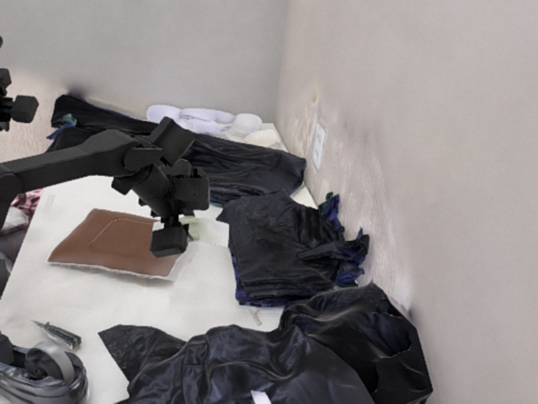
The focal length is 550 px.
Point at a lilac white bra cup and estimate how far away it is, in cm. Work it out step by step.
Location: (192, 113)
Edges: (179, 111), (233, 118)
Size in pixels = √((233 − 179)² + (118 − 111)²) = 54 px
Physical size ≈ 19.5 cm
Depth = focal length × physical size / size in pixels = 550 × 19.5 / 54 = 198.6 cm
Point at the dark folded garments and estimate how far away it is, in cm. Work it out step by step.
Location: (286, 288)
Edges: (241, 288), (313, 294)
Size in pixels = √((313 − 241)² + (294 − 288)²) = 72 px
Physical size ≈ 14.8 cm
Depth = focal length × physical size / size in pixels = 550 × 14.8 / 72 = 113.1 cm
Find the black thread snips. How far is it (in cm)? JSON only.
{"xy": [71, 339], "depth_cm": 97.9}
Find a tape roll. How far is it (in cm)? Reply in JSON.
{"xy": [54, 365], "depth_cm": 83.6}
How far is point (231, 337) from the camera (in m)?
0.856
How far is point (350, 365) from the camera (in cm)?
85.5
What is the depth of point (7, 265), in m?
1.812
